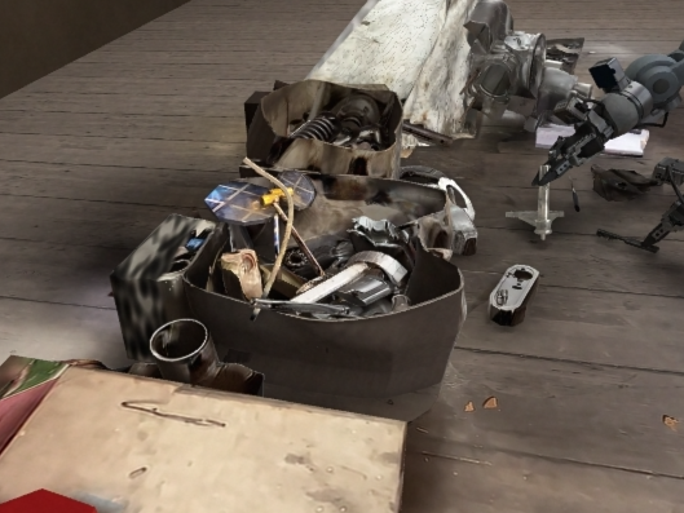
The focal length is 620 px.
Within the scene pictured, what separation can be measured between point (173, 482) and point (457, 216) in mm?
719

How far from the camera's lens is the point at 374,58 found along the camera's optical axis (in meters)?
1.502

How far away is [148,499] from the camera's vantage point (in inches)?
20.35

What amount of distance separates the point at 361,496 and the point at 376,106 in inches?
37.74

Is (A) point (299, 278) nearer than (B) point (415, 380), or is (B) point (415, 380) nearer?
(B) point (415, 380)

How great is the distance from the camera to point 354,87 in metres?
1.337

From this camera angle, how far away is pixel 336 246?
1.042 m

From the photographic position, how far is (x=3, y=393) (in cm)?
62.8

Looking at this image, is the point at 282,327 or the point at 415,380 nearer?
the point at 282,327

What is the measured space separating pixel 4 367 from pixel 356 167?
0.610 m

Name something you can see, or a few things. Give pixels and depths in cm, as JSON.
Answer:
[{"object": "silver engine case", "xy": [498, 73], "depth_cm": 138.2}, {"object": "grey oval cover", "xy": [503, 309], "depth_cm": 92.0}, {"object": "crumpled dark brown sheet", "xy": [632, 180], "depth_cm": 128.6}]

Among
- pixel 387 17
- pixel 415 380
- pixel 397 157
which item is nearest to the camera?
pixel 415 380

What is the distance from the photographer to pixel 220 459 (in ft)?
1.831

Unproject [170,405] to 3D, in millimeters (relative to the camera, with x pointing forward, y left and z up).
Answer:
(619, 175, -151)

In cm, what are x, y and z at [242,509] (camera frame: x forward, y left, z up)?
(51.0, 8.3, -20.9)

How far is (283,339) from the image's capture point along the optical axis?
77.5 centimetres

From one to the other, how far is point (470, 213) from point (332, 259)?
34.7 cm

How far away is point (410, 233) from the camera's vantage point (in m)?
1.035
